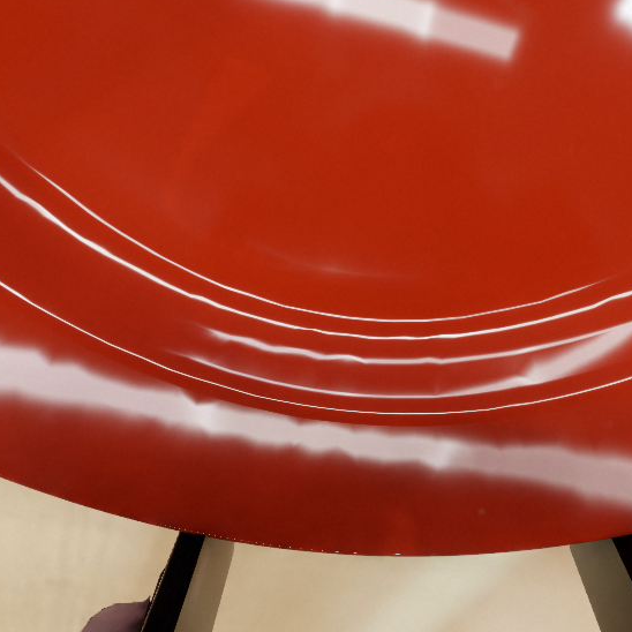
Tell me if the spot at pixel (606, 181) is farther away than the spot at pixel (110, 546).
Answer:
No
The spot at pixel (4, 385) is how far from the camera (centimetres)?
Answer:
10.2
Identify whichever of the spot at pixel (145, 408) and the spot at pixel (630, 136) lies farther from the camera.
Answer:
spot at pixel (145, 408)
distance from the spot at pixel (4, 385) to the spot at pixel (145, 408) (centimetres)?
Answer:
2.4
